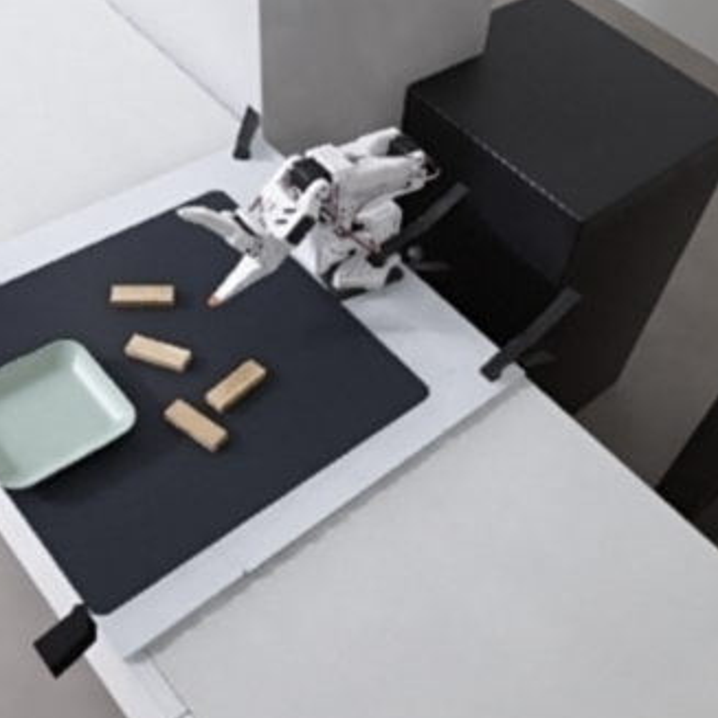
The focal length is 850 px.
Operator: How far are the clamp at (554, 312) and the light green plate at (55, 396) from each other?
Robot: 21.2 inches
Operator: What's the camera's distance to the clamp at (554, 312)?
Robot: 37.7 inches
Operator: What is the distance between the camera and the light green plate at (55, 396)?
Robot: 34.6 inches
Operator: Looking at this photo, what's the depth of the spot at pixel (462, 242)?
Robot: 54.8 inches
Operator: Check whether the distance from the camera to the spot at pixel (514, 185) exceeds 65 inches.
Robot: no
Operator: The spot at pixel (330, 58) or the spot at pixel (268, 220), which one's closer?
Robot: the spot at pixel (268, 220)
